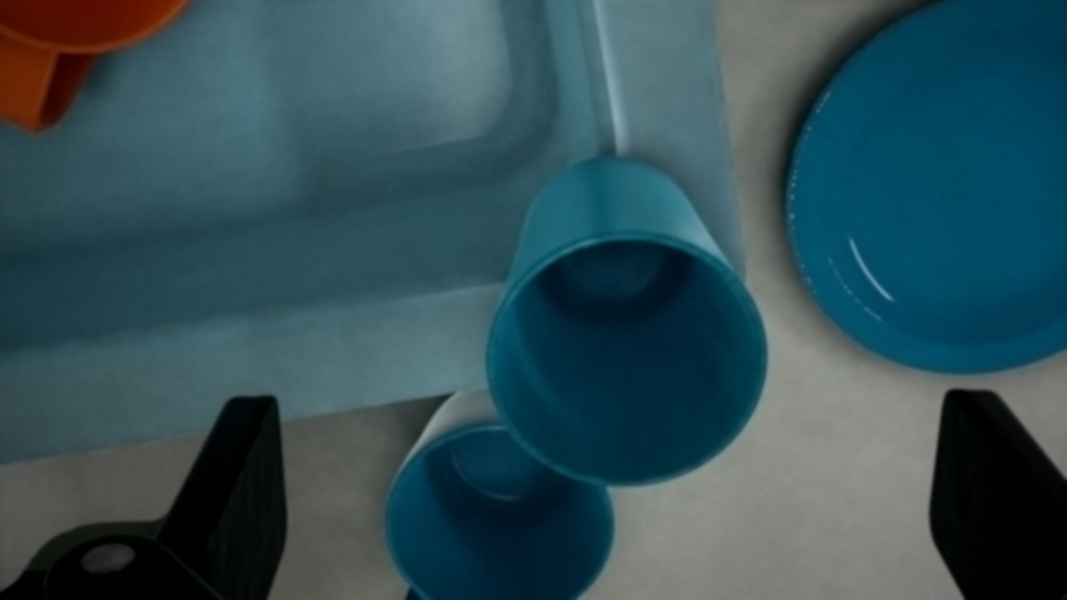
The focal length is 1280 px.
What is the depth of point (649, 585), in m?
0.37
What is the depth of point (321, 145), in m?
0.28
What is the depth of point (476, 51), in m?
0.28
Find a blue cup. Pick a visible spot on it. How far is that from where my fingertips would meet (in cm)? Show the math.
Where the fingertips would meet: at (604, 418), depth ≈ 17.8 cm
Blue cup: at (604, 300), depth ≈ 24.0 cm
Forward = object depth - fingertip depth = 24.0 - 17.8 = 6.2 cm
Right of the fingertips ≈ 0.4 cm
Down from the fingertips ≈ -1.6 cm
Distance = √(forward² + right² + down²) = √(6.2² + 0.4² + (-1.6)²) = 6.4 cm
